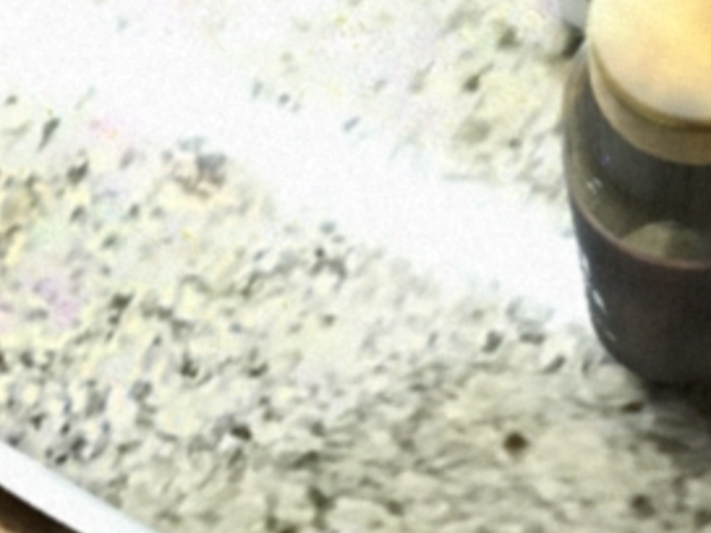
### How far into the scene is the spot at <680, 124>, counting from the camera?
225 millimeters

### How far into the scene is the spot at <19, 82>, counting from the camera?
547 millimeters

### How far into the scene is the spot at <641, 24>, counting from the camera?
234 millimeters

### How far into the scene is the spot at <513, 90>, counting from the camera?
486 millimeters

